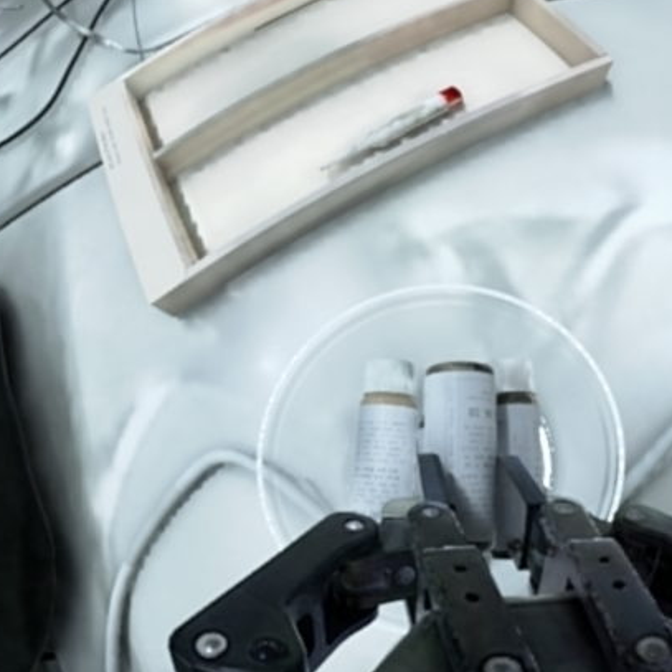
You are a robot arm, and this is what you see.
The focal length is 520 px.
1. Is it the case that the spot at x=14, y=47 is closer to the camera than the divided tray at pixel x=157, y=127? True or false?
False
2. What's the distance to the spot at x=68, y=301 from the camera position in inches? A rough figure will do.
12 inches from the camera.
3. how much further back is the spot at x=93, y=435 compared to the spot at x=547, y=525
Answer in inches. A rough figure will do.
The spot at x=93, y=435 is 6 inches farther back.
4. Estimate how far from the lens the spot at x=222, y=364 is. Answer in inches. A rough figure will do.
Approximately 11 inches.
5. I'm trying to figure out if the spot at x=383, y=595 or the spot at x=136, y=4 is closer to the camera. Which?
The spot at x=383, y=595 is in front.
